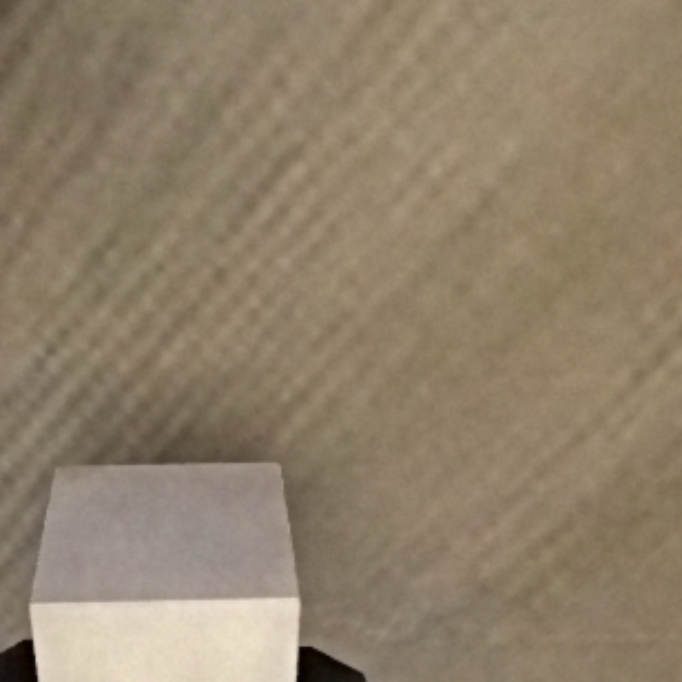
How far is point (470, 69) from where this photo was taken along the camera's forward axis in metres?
0.150

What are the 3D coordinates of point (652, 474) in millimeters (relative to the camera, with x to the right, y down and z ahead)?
(53, 24, 183)

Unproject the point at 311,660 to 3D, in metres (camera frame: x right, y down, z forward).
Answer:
(-0.004, 0.040, 0.125)

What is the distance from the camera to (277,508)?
124 mm

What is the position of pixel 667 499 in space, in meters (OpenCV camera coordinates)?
(0.056, 0.028, 0.186)

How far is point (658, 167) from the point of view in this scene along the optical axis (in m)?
0.159

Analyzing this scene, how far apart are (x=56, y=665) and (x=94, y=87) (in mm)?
79

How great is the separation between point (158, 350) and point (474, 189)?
54mm

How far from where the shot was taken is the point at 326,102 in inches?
5.86

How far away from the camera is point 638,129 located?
0.156 meters

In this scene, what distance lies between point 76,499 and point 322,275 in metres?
0.055

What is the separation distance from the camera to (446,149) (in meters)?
0.154

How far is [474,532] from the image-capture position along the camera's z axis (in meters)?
0.184

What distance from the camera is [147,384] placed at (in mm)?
164

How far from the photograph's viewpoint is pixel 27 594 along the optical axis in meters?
0.179
